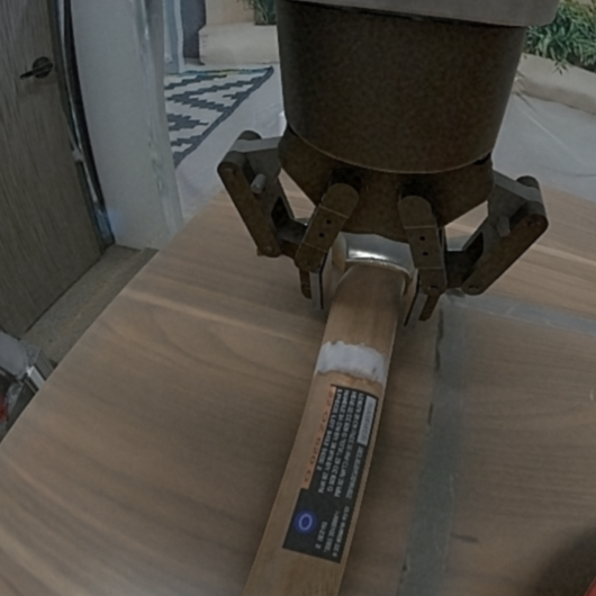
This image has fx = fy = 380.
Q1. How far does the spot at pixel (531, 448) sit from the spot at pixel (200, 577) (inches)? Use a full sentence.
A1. The straight-line distance between the spot at pixel (200, 577) and the spot at pixel (531, 448) is 6.7 inches.

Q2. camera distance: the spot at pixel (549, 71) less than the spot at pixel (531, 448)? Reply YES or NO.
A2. NO.

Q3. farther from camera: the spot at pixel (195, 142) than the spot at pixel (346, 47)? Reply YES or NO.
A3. YES.

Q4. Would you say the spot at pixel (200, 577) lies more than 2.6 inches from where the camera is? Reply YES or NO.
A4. YES.

